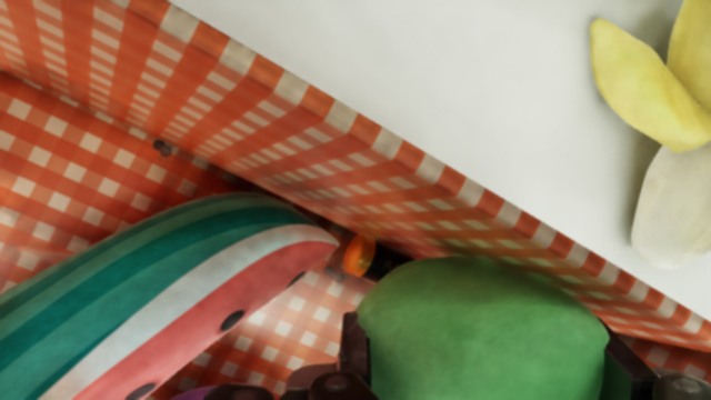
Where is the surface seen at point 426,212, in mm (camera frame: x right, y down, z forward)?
(17, 3, 136)

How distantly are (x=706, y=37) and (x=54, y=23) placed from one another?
206 mm

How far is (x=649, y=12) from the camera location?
0.790 ft

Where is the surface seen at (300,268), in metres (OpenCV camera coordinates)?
(-0.016, 0.020, 0.165)

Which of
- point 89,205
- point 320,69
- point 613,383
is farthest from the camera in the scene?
point 320,69

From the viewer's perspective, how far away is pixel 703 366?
0.159m

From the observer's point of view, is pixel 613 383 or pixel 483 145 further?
pixel 483 145

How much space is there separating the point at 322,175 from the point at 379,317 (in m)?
0.039

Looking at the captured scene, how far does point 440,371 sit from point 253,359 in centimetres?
9.5

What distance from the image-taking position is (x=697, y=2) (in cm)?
20.9

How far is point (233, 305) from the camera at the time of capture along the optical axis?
151 mm

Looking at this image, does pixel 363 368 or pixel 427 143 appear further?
pixel 427 143

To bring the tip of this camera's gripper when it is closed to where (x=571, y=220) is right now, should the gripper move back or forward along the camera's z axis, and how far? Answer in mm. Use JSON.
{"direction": "forward", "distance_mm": 81}

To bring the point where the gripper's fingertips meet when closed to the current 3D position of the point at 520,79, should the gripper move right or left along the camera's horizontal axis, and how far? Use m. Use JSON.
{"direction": "right", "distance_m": 0.034}

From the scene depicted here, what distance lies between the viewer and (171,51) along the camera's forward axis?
101 mm

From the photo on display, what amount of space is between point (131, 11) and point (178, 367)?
3.88 inches

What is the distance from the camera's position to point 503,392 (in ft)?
0.420

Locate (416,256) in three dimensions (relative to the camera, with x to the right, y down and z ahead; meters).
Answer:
(0.021, 0.019, 0.199)

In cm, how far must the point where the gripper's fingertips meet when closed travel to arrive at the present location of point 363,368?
5.0

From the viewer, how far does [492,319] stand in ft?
0.447

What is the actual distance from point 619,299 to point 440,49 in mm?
115

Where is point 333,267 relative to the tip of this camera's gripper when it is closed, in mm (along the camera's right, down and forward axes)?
(-40, -16, 38)

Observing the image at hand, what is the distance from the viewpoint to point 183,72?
0.109 metres

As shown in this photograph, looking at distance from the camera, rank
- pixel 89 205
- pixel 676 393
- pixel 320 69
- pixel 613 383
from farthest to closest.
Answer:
pixel 320 69
pixel 89 205
pixel 613 383
pixel 676 393

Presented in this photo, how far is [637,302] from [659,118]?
0.337ft

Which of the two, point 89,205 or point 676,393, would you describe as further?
point 89,205

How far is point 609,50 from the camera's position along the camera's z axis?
8.97 inches
